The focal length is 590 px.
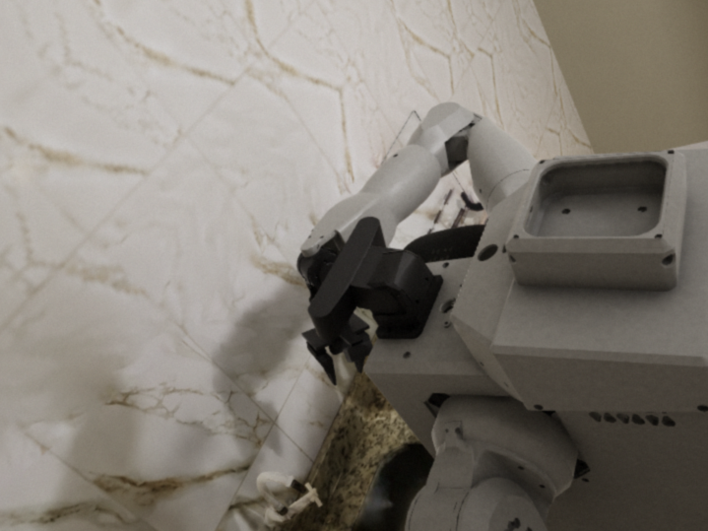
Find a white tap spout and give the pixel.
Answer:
(260,483)

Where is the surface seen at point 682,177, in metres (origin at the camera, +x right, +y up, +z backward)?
(0.273, 0.073, -0.510)

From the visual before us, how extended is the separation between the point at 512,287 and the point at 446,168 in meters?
0.638

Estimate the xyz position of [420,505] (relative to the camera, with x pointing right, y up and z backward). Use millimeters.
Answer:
(69, -249, -619)

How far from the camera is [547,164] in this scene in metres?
0.578

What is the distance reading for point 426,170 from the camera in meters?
1.084

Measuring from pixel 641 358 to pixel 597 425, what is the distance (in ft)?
0.577

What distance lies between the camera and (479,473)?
605 mm

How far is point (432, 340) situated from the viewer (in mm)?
683

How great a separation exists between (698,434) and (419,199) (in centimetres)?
62.5

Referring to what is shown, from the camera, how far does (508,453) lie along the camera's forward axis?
61.1 centimetres

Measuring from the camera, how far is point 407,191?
3.450 ft

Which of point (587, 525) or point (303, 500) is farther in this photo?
point (303, 500)

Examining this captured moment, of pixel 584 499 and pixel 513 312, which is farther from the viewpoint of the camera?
pixel 584 499

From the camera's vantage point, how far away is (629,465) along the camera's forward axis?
63.1 centimetres

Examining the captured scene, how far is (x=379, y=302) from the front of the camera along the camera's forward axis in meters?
0.707

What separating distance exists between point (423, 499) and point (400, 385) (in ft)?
0.433

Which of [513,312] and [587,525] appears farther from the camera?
[587,525]
